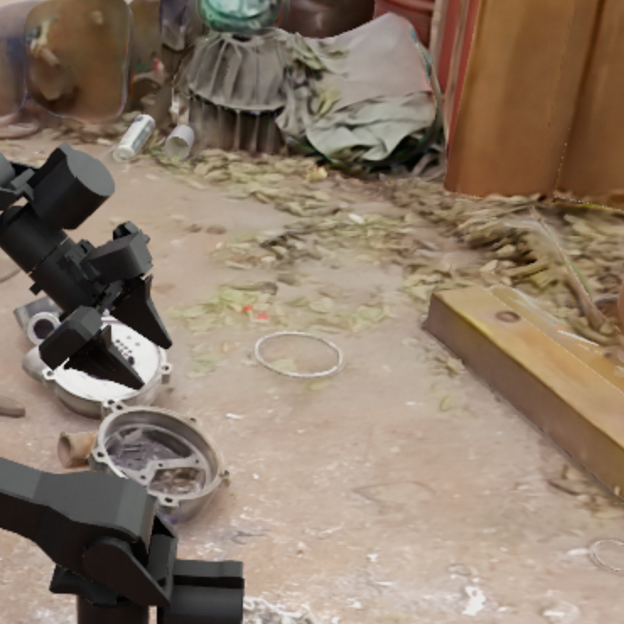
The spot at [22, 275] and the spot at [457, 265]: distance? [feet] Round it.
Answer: 3 ft
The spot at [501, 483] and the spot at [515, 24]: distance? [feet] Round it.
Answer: 4 ft
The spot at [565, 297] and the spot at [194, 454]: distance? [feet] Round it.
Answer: 3 ft
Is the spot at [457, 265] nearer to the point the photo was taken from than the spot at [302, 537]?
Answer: no
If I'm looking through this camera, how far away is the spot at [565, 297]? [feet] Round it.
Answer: 7 ft
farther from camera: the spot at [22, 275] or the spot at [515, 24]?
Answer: the spot at [515, 24]
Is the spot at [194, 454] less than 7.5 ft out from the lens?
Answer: yes
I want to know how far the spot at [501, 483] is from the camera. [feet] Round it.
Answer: 5 ft
